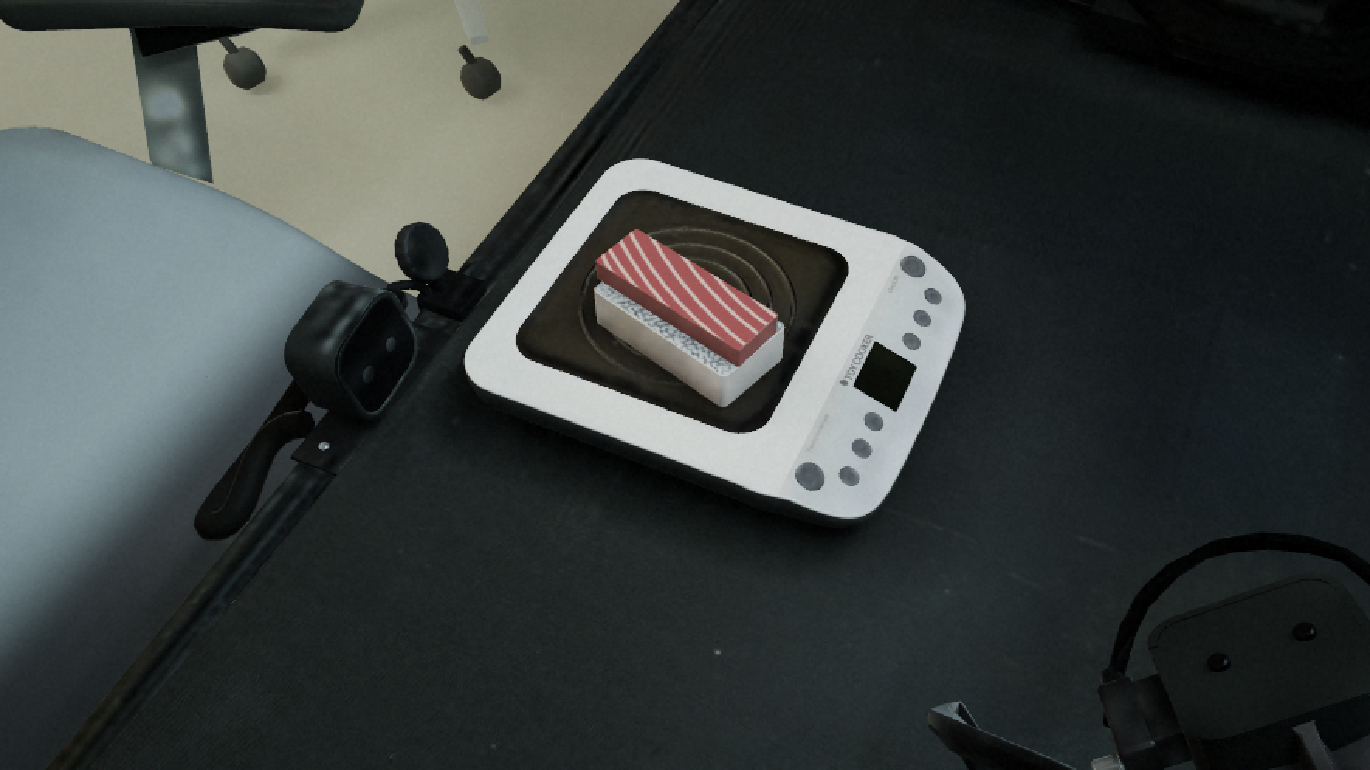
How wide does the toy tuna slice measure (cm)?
2.7 cm.
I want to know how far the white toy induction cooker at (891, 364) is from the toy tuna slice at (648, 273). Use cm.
10.8 cm.
